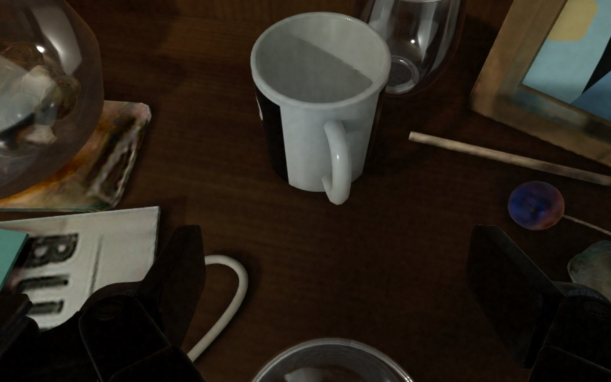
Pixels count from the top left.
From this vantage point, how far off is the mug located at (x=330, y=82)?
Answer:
28.7 cm
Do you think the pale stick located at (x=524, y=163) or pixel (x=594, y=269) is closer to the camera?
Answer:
pixel (x=594, y=269)
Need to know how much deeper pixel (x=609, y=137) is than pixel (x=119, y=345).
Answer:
20.5 cm
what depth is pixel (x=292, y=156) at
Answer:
24.7 cm
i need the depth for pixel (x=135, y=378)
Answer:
5.9 cm
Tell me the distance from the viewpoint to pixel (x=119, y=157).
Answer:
29.4 cm
